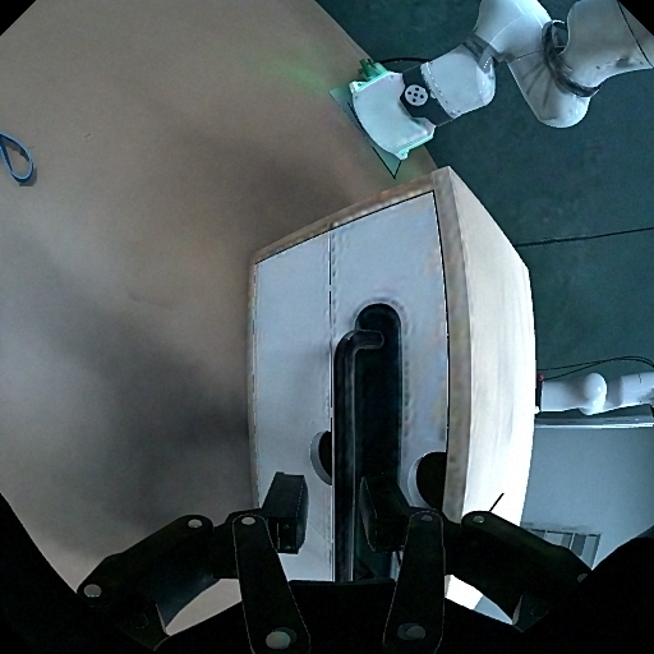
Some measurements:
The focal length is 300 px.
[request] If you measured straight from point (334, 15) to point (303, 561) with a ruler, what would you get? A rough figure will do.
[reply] roughly 0.97 m
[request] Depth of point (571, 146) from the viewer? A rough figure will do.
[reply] roughly 0.45 m
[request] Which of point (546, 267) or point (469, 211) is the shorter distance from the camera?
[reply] point (469, 211)
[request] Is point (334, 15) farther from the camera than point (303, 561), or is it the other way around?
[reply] point (334, 15)
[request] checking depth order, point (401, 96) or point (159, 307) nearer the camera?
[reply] point (159, 307)
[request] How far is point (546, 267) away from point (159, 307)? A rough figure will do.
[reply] roughly 0.97 m
